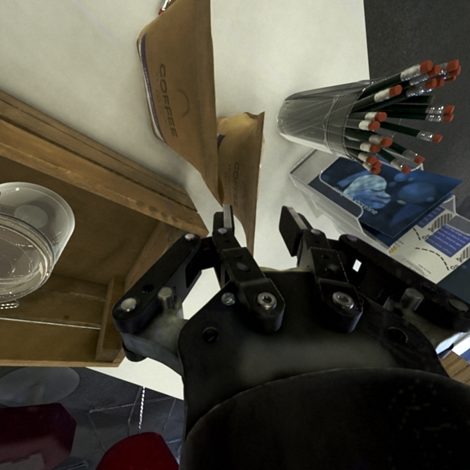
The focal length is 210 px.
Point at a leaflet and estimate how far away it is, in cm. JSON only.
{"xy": [398, 200], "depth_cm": 27.2}
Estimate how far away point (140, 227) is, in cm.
33.0
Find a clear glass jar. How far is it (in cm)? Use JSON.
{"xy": [7, 262], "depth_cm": 19.5}
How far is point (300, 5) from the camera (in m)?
0.268
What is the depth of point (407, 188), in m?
0.275
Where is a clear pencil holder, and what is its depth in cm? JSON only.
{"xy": [298, 125], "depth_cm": 27.6}
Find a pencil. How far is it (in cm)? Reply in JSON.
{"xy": [402, 108], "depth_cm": 21.5}
